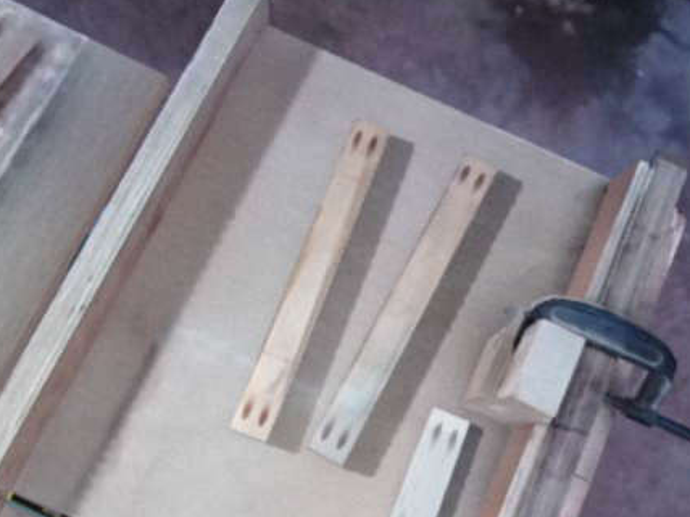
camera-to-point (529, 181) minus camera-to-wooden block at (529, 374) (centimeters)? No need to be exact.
24 cm

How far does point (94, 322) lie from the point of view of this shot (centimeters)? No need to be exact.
103 cm

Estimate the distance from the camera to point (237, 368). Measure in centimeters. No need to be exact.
107 cm

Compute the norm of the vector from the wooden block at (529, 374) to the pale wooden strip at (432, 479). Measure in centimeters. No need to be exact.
20 cm

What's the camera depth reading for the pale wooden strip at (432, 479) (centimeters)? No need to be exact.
104 cm

